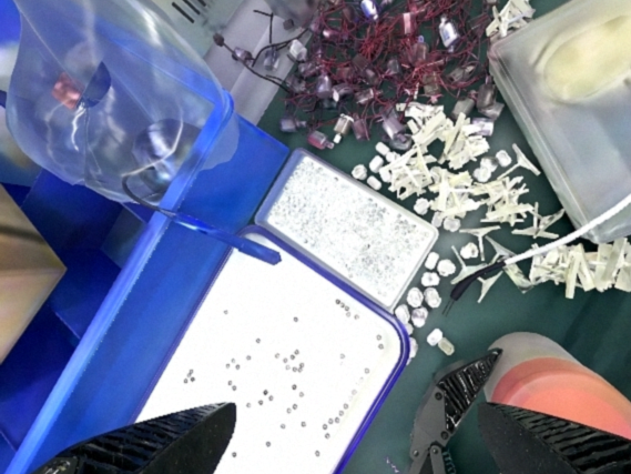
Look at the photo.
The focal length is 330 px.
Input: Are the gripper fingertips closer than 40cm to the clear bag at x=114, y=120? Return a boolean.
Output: true
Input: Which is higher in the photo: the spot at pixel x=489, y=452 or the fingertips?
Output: the fingertips
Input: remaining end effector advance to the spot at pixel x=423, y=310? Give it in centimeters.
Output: about 14.2cm
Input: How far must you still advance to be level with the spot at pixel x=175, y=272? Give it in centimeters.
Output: about 15.1cm
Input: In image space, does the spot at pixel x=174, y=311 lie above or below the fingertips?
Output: above
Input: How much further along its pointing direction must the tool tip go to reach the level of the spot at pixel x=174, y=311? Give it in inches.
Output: about 7.4in
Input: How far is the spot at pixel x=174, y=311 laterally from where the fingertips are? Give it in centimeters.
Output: left: 18.3cm
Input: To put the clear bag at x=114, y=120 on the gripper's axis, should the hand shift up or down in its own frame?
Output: up
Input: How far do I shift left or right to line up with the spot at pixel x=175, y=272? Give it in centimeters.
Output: left: 16.5cm
